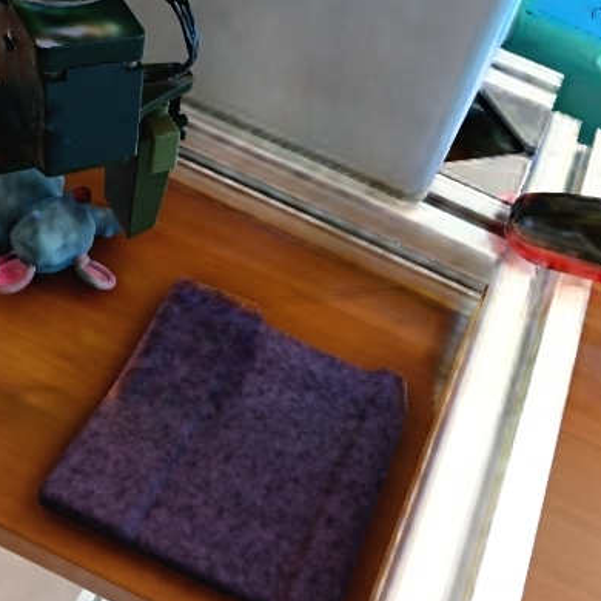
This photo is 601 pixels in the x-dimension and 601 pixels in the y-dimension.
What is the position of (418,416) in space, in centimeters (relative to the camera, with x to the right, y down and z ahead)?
(4.7, 4.6, 33.0)

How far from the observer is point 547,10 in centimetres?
47.0

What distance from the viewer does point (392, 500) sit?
0.30m

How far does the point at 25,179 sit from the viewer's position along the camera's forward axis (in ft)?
1.09

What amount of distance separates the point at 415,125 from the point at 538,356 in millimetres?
100

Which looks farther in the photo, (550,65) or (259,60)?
(550,65)

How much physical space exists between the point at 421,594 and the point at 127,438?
0.362 ft

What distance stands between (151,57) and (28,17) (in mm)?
136

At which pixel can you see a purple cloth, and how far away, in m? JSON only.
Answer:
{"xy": [271, 433], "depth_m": 0.301}

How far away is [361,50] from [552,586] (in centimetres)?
20.6

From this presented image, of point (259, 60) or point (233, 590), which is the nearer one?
point (233, 590)

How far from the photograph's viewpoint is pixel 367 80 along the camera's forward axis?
0.32 metres

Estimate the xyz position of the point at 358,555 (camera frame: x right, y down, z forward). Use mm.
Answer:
(20, 88, 288)

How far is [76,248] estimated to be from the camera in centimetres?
32.6

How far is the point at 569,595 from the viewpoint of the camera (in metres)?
0.29

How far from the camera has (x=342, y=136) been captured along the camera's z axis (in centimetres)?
33.9

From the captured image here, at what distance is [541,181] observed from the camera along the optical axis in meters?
0.38

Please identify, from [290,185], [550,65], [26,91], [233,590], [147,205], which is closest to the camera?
[26,91]
